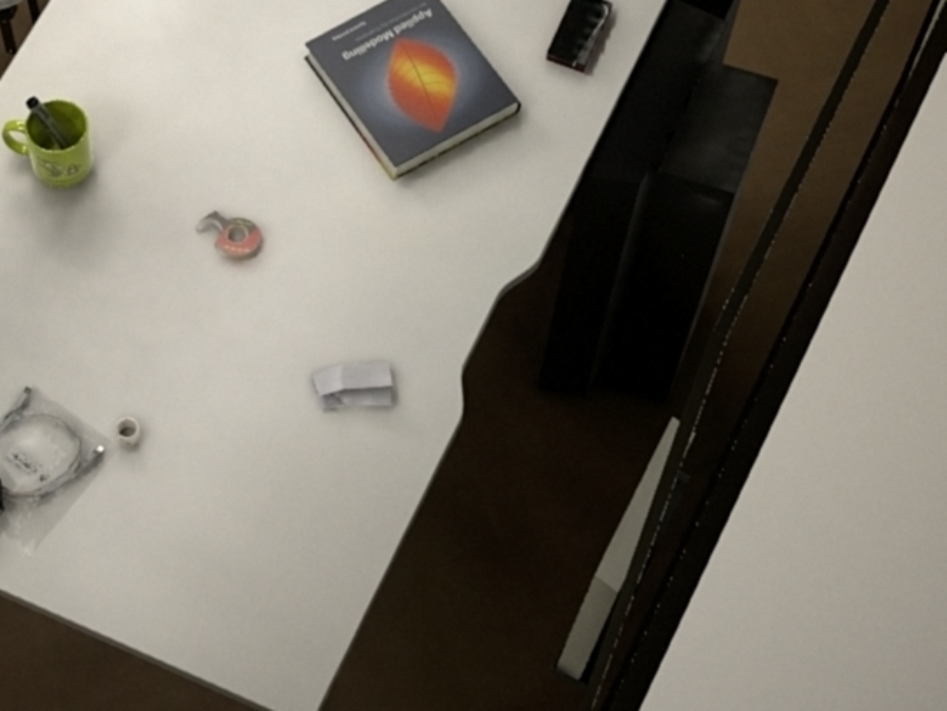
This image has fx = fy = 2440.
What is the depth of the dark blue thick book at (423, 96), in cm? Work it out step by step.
True size ≈ 23.8 cm
Opposite edges: (362, 11), (458, 144)
Size in pixels = √((458 - 362)² + (144 - 11)²) = 164 px
Depth = focal length × true size / size in pixels = 2440 × 23.8 / 164 = 354.1 cm
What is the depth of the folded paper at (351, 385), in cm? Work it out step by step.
True size ≈ 10.1 cm
Opposite edges: (315, 387), (392, 383)
Size in pixels = √((392 - 315)² + (387 - 383)²) = 77 px
Depth = focal length × true size / size in pixels = 2440 × 10.1 / 77 = 320.1 cm
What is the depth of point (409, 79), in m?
3.376
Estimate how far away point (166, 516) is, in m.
3.096
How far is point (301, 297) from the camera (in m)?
3.255
